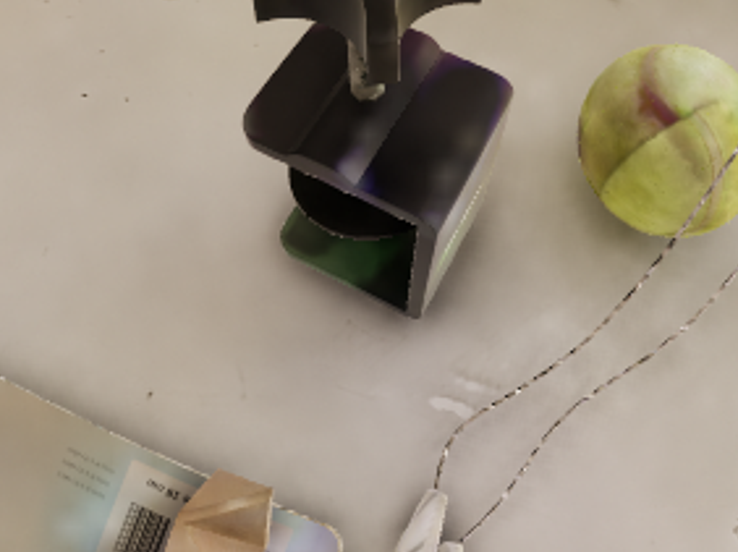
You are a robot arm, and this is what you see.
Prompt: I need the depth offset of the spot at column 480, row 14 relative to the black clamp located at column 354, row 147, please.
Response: 0.110 meters behind.

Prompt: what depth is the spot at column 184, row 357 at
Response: It's about 0.203 meters away.

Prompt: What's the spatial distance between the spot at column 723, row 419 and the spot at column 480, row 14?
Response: Around 0.182 meters, point to point.

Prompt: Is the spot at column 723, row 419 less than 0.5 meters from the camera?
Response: yes

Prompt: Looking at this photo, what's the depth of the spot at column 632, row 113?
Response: Maybe 0.172 meters.

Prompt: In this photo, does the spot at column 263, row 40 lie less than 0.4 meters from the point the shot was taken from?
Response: yes

